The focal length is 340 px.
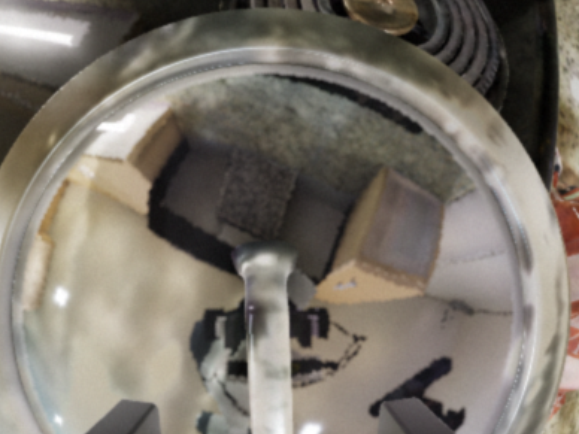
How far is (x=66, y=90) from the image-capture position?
131 mm

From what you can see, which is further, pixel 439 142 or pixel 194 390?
pixel 439 142

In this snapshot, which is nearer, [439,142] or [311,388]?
[311,388]

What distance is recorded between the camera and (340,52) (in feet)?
0.463

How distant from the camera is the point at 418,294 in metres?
0.127

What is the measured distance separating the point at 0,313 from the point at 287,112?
0.164 metres

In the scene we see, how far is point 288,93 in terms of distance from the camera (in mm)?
142

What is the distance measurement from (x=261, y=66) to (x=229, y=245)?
8.4 centimetres

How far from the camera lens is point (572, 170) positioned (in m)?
0.282

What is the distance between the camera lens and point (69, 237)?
12.6 cm

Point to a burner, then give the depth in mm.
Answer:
[376, 12], 204 mm

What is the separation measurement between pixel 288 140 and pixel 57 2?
0.879 ft

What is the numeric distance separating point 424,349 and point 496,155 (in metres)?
0.094

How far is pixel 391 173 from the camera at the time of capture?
0.448 ft

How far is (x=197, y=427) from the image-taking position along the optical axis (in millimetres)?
112

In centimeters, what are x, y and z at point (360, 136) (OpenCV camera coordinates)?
(3.0, -3.4, 13.9)

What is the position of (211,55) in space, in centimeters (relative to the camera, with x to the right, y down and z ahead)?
(-3.4, -7.2, 13.9)
